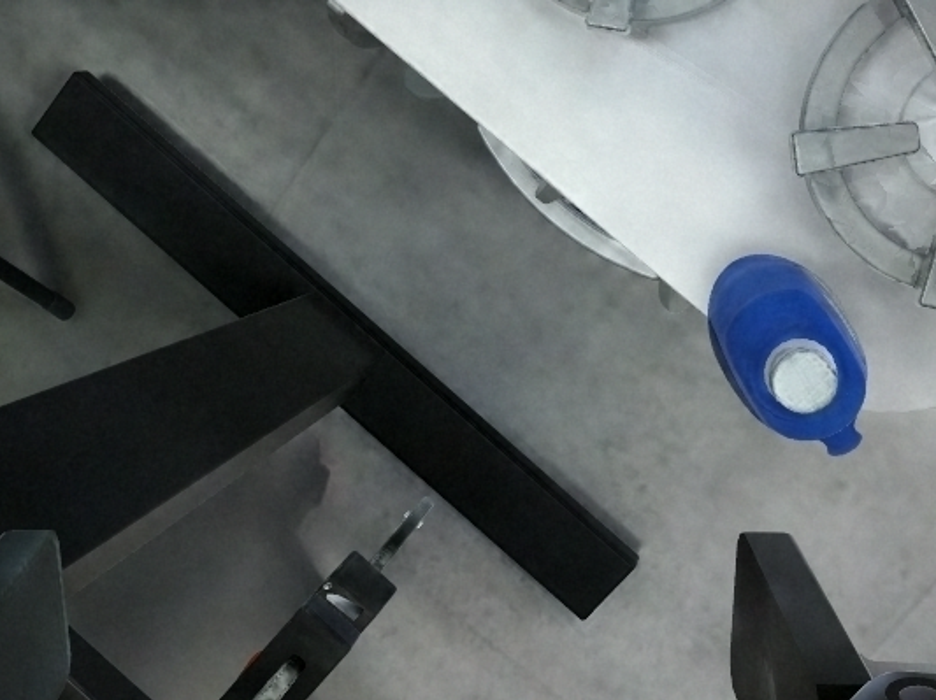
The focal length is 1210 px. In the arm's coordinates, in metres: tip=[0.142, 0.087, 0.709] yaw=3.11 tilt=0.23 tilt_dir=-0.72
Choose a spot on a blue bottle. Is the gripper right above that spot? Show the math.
Blue bottle: pixel (792, 297)
Spot straight below the gripper: (641, 241)
Offset right in the picture ≈ 0.072 m
Offset up in the picture ≈ 0.011 m (measured parallel to the ground, though from here the point appears below the landing spot)
Picture right, in the arm's axes = (cos(yaw), sin(yaw)) = (cos(3.11), sin(3.11)) = (-1.000, 0.032)
Picture up, in the arm's axes = (-sin(yaw), cos(yaw)) = (-0.032, -1.000)
Move = offset right × picture right + offset up × picture up = 0.072 × (-1.000, 0.032) + 0.011 × (-0.032, -1.000) = (-0.072, -0.009) m
New position = tip + move = (0.142, 0.087) + (-0.072, -0.009) = (0.070, 0.078) m
Length of the move = √((-0.072)² + (-0.009)²) = 0.073 m
Lined up (within 0.02 m)? 0.073 ≥ 0.02, so no
